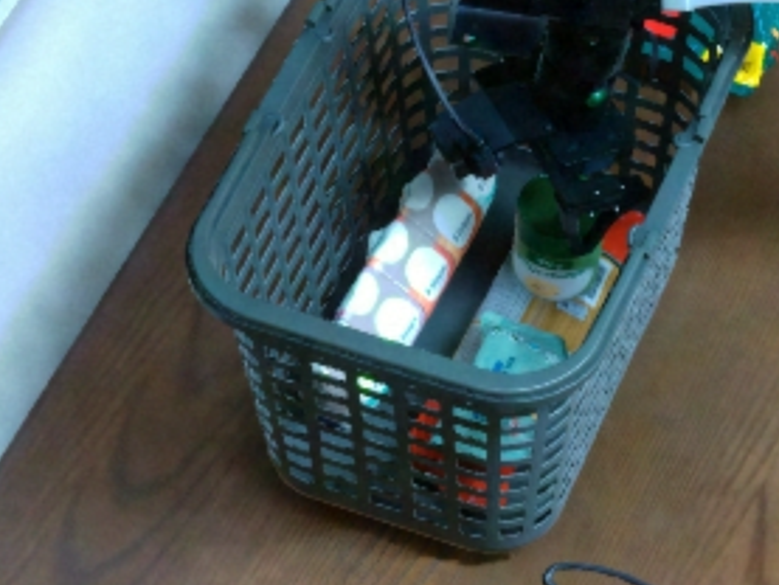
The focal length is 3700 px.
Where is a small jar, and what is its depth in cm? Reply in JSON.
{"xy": [583, 271], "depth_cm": 276.3}
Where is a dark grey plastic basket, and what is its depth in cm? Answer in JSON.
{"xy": [383, 448], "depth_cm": 260.0}
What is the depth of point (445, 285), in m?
2.80
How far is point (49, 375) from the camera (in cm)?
280.3
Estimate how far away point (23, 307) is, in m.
2.71
